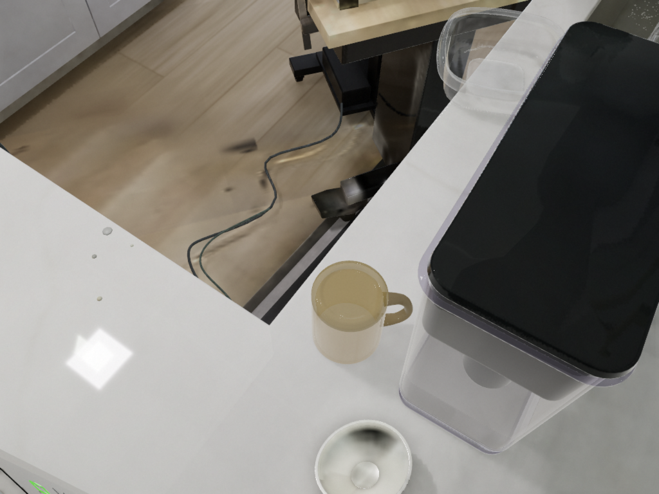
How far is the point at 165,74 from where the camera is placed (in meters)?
2.115

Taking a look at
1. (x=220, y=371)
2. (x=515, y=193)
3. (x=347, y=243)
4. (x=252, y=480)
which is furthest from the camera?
(x=347, y=243)

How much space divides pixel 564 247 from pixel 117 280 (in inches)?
18.28

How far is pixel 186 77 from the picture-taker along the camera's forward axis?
6.915 feet

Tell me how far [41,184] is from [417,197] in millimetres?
447

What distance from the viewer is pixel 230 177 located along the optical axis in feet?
6.149

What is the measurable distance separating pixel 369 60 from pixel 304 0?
2.252ft

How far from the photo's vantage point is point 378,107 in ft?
5.673

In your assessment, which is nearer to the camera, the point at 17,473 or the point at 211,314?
the point at 17,473

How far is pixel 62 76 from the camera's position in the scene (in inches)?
82.72

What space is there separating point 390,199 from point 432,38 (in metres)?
0.689

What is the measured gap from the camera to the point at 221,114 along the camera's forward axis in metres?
2.015

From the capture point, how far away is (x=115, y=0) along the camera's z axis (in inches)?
79.16

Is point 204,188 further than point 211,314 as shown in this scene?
Yes

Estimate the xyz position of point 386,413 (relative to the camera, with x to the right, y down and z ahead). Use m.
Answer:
(0.054, 0.159, 0.566)

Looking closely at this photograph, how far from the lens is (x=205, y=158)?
191.4 cm

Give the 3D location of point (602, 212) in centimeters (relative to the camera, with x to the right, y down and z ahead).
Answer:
(17.3, -2.2, 37.4)
